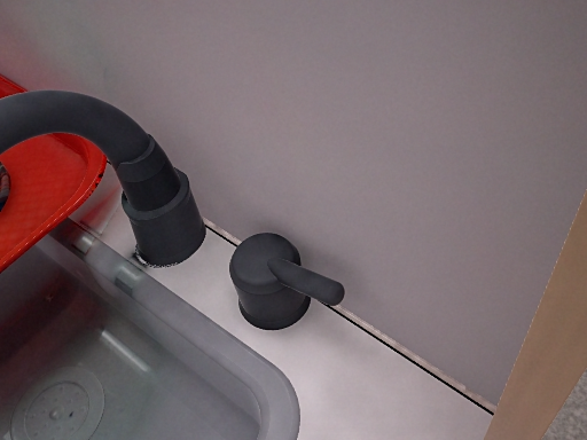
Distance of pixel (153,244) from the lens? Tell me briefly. Pixel (153,244) appears at a camera distance of 13.5 inches.
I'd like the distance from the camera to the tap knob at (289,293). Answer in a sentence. The camera's distance to the tap knob at (289,293) comes out to 11.7 inches.
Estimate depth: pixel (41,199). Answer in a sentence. The estimated depth of pixel (41,199) from the camera is 15.6 inches.
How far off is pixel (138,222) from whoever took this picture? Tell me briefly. The depth of pixel (138,222) is 12.9 inches.
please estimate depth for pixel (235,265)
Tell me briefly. The camera depth at pixel (235,265) is 11.7 inches.
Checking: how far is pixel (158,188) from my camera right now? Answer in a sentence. Seen from the camera, pixel (158,188) lies at a depth of 12.5 inches.
